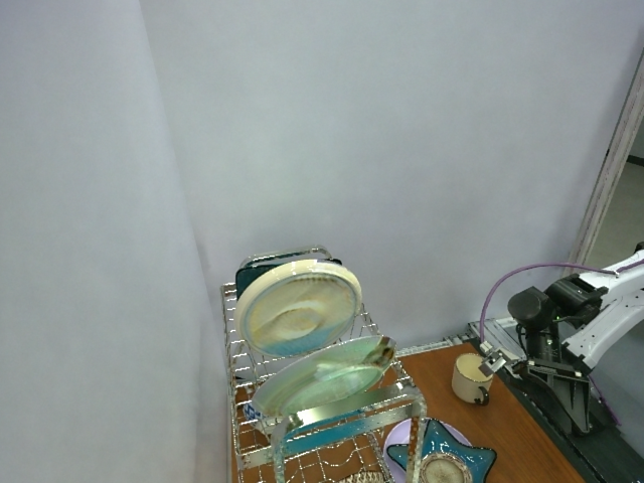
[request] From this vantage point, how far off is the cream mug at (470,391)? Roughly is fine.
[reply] ~86 cm
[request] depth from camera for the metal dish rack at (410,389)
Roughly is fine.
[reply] ~44 cm
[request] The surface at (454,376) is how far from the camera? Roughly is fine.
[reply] ~90 cm
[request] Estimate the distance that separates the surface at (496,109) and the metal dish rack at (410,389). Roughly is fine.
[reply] ~67 cm
